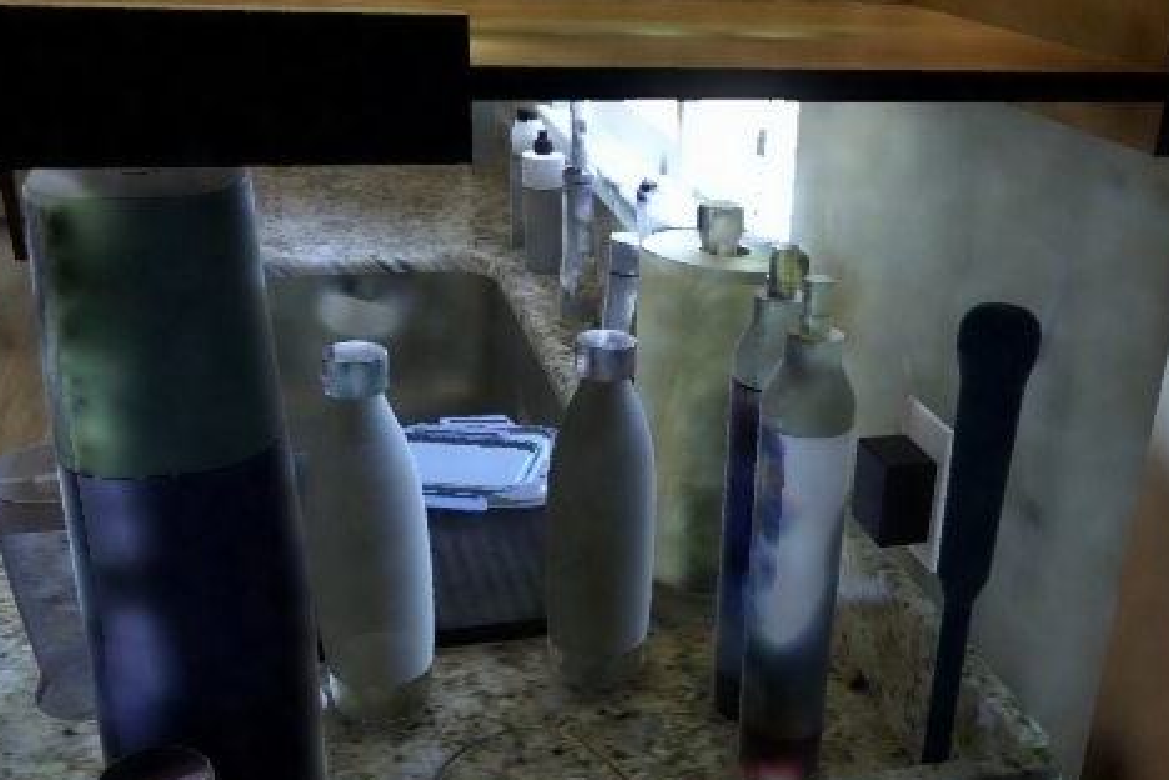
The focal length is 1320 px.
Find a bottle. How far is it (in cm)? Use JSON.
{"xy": [585, 646], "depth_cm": 101.0}
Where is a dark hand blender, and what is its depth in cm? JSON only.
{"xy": [982, 448], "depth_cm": 76.0}
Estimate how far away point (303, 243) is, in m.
2.12
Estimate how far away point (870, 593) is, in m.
1.02
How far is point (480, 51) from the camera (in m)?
0.57
